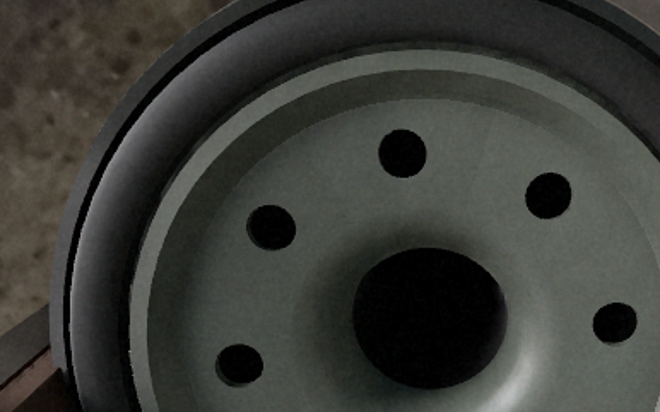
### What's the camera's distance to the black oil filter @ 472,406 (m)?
0.053 metres

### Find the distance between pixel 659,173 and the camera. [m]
0.041 metres

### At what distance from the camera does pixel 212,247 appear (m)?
0.053 metres

